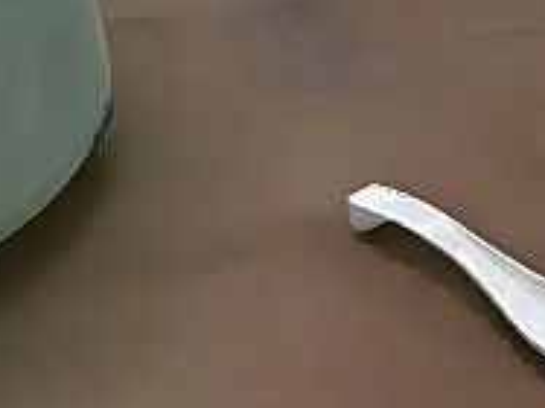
> Quick one: depth of the spot at (479, 246)? (in metres) Number only.
0.455
> Give the depth of the spot at (324, 383) relative to the camera. (in metres) Number only.
0.428
> Under 0.3 meters from the camera, the spot at (459, 298)?
no
> Can you see whether the spot at (313, 30) or the spot at (161, 246) is farther from the camera?
spot at (313, 30)
> Give the depth of the spot at (272, 123) relative to the camera. (in metres) Number only.
0.551
